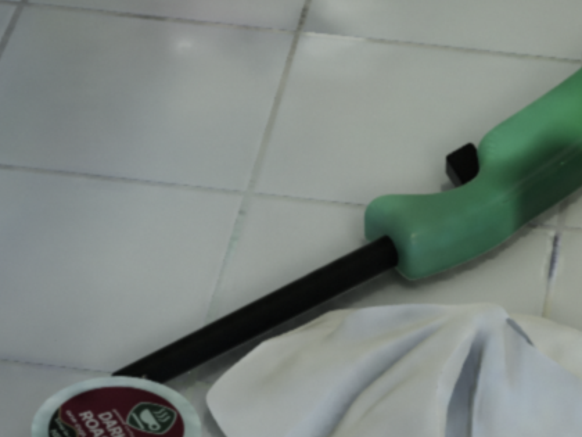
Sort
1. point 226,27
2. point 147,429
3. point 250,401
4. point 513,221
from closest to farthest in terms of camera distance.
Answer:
point 147,429 → point 250,401 → point 513,221 → point 226,27

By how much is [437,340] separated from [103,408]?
108mm

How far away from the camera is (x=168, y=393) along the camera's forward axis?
88.8 cm

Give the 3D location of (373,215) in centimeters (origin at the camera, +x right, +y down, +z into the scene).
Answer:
(2.9, -0.1, 101.7)

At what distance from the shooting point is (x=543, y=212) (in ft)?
3.423

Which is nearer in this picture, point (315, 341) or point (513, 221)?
point (315, 341)

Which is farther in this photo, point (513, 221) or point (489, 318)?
point (513, 221)

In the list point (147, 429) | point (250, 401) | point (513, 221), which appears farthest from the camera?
point (513, 221)

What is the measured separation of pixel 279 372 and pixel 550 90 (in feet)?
0.627

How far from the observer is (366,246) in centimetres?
100.5

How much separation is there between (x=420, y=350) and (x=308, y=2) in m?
0.286

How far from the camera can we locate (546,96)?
107.3 cm

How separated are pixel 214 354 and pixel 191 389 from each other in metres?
0.013

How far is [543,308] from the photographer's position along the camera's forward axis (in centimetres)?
100.5

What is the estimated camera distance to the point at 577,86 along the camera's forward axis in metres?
1.077

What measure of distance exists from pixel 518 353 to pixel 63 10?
12.23 inches

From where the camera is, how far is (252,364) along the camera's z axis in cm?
95.6

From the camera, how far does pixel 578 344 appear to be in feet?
3.189

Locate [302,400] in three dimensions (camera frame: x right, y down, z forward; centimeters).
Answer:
(0.4, 5.7, 92.9)

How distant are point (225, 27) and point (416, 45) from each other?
0.247ft

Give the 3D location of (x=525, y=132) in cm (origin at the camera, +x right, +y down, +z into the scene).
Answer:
(8.4, -3.1, 105.3)

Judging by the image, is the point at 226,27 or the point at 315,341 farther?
the point at 226,27

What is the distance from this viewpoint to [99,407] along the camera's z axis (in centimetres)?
88.0
